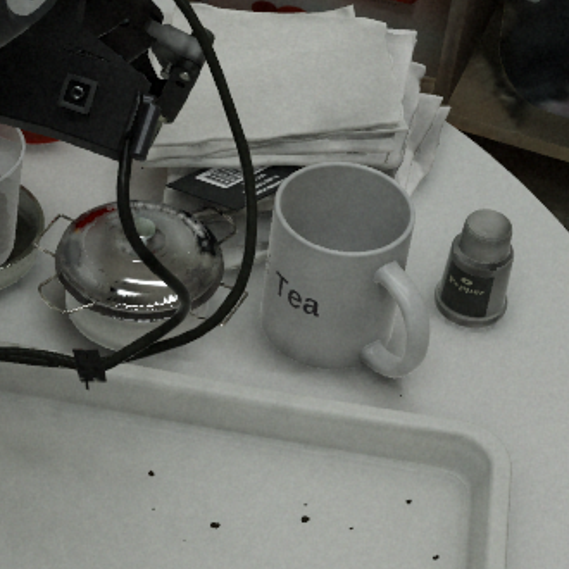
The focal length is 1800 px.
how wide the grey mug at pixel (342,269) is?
85 millimetres
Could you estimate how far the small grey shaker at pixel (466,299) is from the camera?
1095 millimetres
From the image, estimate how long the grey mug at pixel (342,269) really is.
121 millimetres
